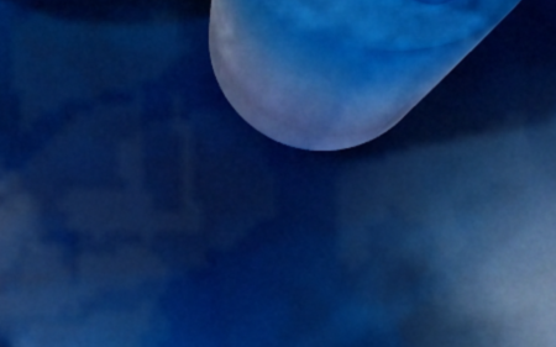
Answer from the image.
more distant: the point at x=351, y=115 or the point at x=484, y=332: The point at x=484, y=332
dist the point at x=199, y=152 to the point at x=305, y=178: 38 mm
depth reading for the point at x=305, y=178: 285 mm
the point at x=199, y=152 distance from viewpoint: 283 mm
distance from camera to the point at x=84, y=117: 280 mm
camera depth of the point at x=309, y=171: 286 mm
